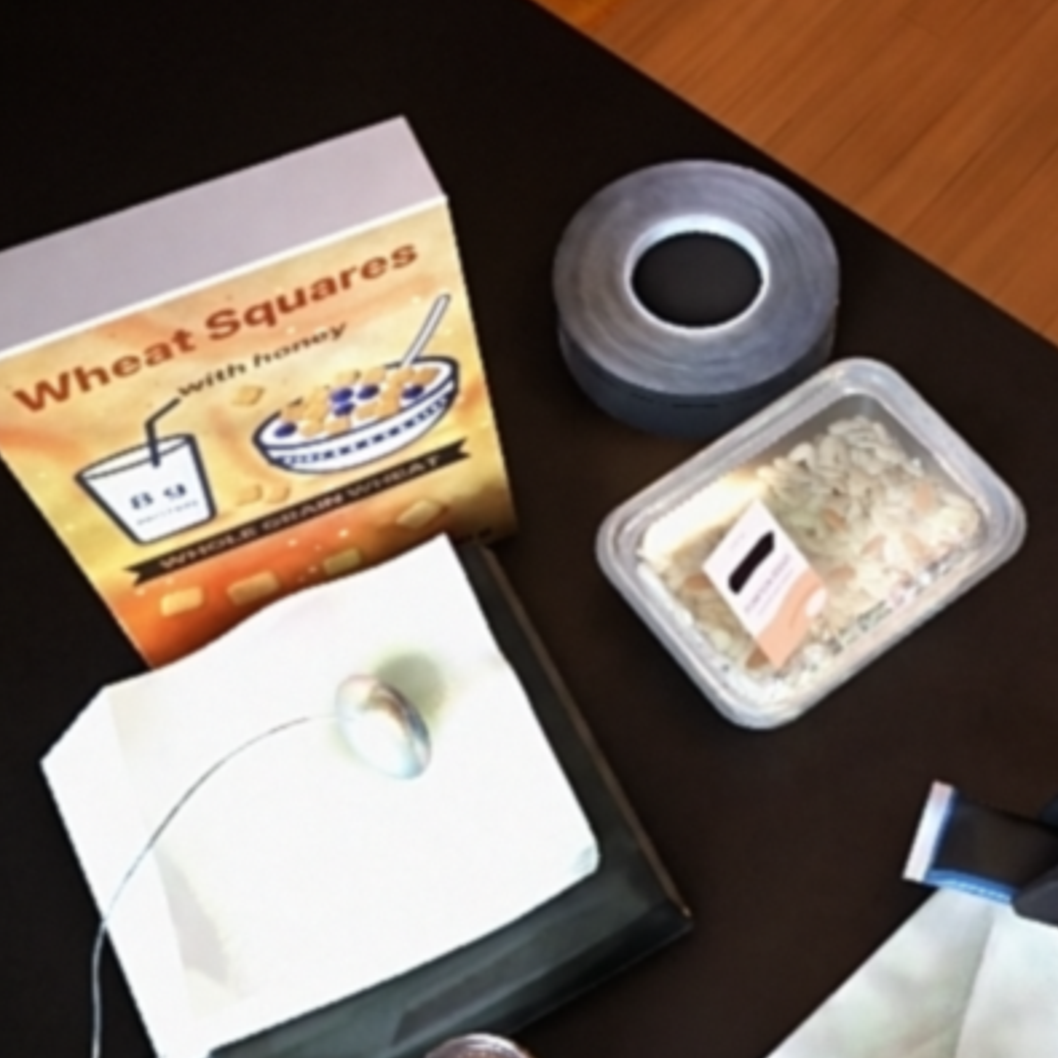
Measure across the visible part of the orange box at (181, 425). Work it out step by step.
True size ≈ 19.3 cm
Edge pixels: (18, 481), (473, 327)
Apparent size = √((473 − 18)² + (481 − 327)²) = 480 px
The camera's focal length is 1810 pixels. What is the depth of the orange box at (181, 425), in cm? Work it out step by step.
Depth = focal length × true size ÷ apparent size = 1810 × 19.3 ÷ 480 = 72.8 cm
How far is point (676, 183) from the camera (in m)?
1.011
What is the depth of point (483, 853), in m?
0.782
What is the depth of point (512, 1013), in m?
0.812
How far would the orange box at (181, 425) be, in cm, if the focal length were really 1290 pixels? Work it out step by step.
Depth = focal length × true size ÷ apparent size = 1290 × 19.3 ÷ 480 = 51.9 cm
